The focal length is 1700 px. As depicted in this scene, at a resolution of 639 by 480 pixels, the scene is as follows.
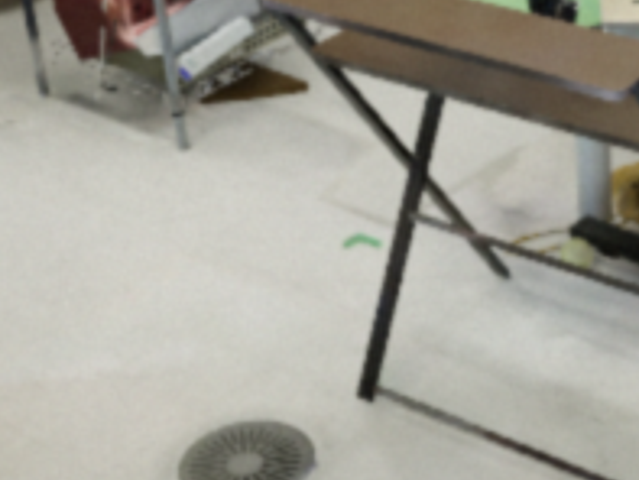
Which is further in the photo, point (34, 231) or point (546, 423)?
point (34, 231)

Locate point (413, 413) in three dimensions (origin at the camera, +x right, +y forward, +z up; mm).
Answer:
(164, 2985, -303)

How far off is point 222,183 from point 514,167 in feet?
2.11

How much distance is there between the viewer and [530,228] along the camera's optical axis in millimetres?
3475

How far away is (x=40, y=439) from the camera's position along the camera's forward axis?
3043 millimetres

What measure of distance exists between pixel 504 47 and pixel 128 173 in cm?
170.7

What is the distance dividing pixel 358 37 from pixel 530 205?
995 mm

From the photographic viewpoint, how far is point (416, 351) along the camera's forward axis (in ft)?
10.31

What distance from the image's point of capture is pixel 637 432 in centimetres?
286.7

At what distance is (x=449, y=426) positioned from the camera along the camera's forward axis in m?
2.94

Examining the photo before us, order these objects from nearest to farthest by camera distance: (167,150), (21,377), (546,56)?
1. (546,56)
2. (21,377)
3. (167,150)

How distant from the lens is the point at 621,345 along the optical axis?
3.09m

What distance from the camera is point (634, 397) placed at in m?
2.95

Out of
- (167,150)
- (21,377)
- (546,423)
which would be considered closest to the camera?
(546,423)

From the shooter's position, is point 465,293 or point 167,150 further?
point 167,150

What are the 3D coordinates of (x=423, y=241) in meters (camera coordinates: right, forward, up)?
(0.211, 3.476, -0.004)

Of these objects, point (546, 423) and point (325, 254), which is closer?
point (546, 423)

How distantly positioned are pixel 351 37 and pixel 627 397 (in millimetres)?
820

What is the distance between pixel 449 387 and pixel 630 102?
32.15 inches

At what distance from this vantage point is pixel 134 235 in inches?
142.49

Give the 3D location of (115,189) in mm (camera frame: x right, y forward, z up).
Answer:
(-446, 3799, 112)

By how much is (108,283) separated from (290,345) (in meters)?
0.46

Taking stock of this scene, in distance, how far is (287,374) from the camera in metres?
3.13
